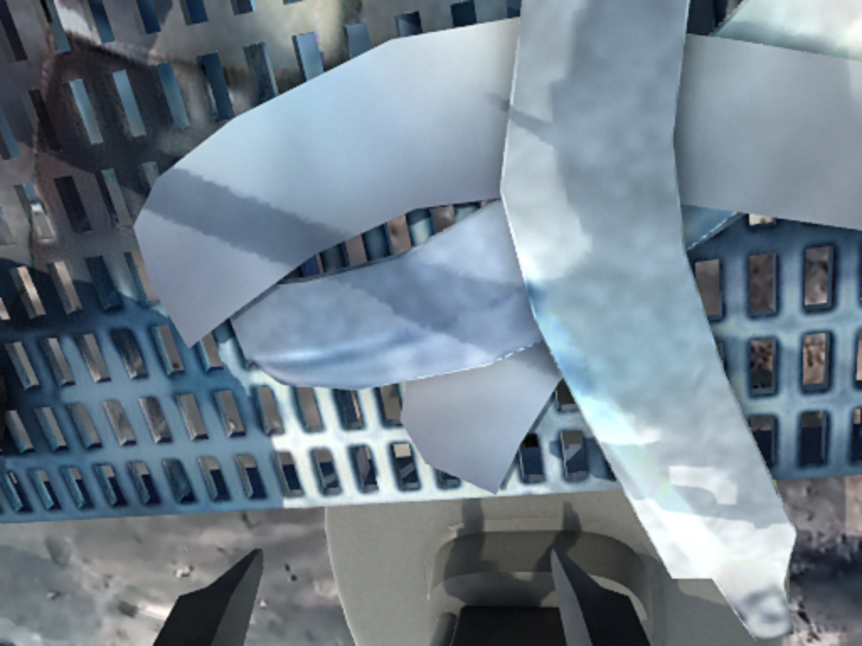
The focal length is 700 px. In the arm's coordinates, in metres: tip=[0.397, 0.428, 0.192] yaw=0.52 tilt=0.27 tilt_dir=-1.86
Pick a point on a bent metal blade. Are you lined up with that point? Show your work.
Bent metal blade: at (600, 160)
Where the gripper would land: (465, 379)
Offset right in the picture: about 0.046 m
Offset up in the picture: about 0.097 m
Picture right, in the arm's axes = (cos(yaw), sin(yaw)) = (cos(0.52), sin(0.52)) = (0.868, 0.497)
Picture up, in the arm's axes = (-sin(yaw), cos(yaw)) = (-0.497, 0.868)
Move = offset right * picture right + offset up * picture up = 0.046 * (0.868, 0.497) + 0.097 * (-0.497, 0.868) = (-0.008, 0.107) m
New position = tip + move = (0.397, 0.428) + (-0.008, 0.107) = (0.389, 0.535) m
Length of the move = sqrt((-0.008)^2 + 0.107^2) = 0.107 m
Lined up (within 0.02 m)? 0.107 >= 0.02, so no
